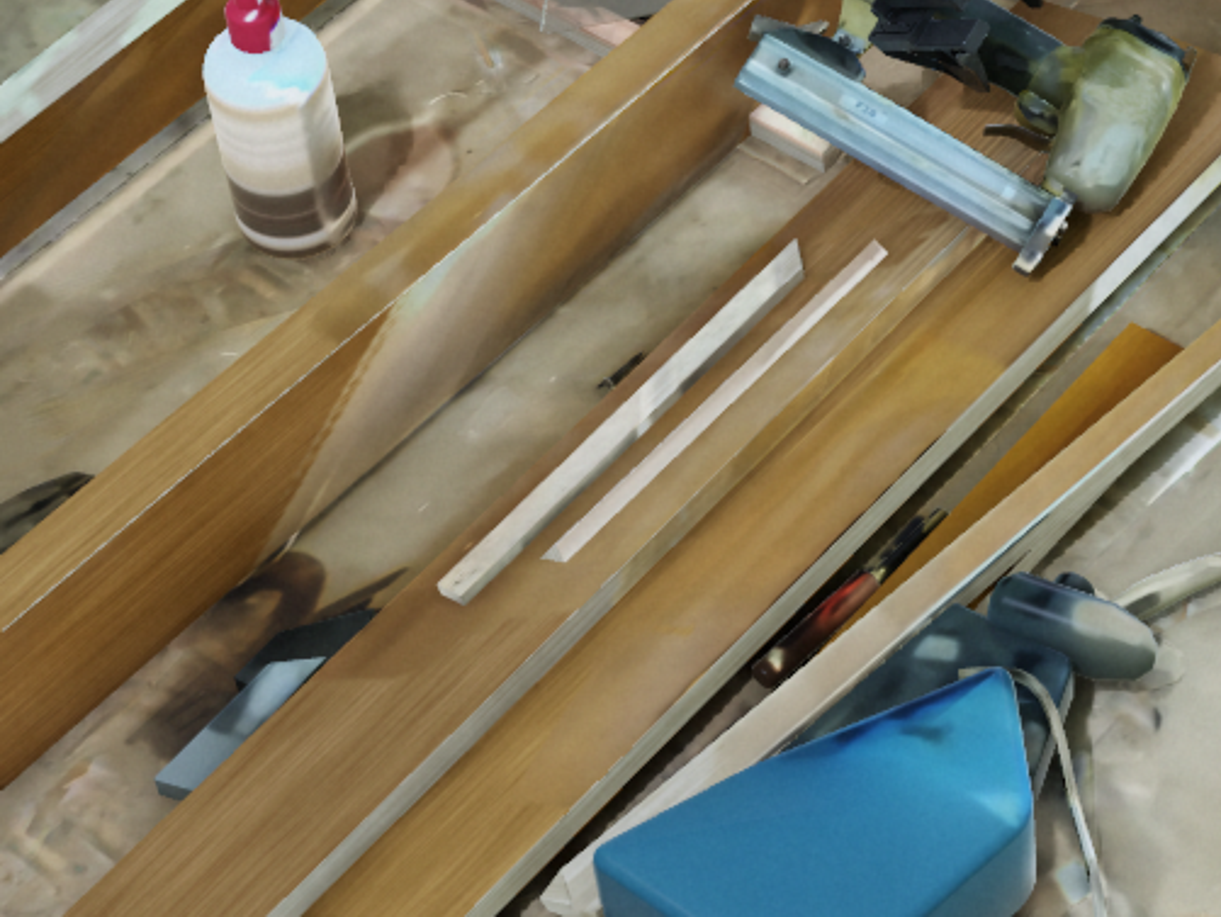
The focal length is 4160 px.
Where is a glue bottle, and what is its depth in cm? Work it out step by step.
Location: (273, 173)
Opposite edges: (221, 153), (340, 128)
Size in pixels = √((340 - 221)² + (153 - 128)²) = 122 px
Physical size ≈ 7.4 cm
Depth = focal length · physical size / size in pixels = 4160 · 7.4 / 122 = 252.3 cm
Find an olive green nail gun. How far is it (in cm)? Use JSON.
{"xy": [1071, 96], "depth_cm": 255.7}
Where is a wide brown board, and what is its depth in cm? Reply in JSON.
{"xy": [781, 555], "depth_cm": 239.5}
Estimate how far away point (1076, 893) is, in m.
2.273
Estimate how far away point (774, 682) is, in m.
2.361
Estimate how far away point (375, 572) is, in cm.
243.9
